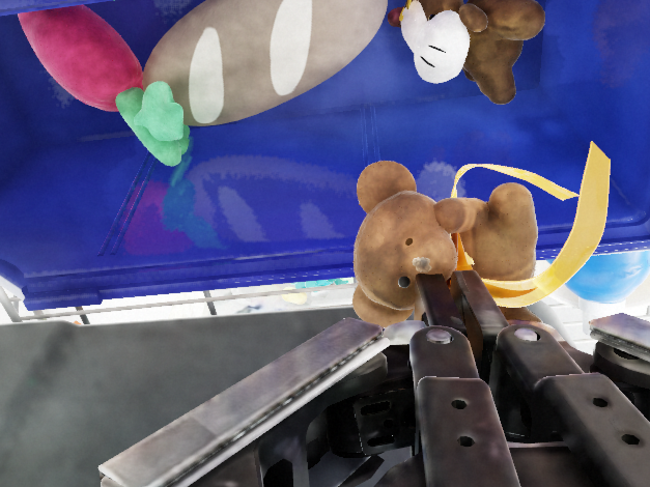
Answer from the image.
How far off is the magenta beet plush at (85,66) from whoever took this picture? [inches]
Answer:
10.9 inches
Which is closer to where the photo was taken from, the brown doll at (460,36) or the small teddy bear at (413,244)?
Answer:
the small teddy bear
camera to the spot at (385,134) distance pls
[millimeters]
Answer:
316 millimeters
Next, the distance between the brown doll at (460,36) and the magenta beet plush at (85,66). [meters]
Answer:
0.176 meters
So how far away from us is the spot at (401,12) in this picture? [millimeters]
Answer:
296 millimeters
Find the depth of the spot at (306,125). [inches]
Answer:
13.2 inches
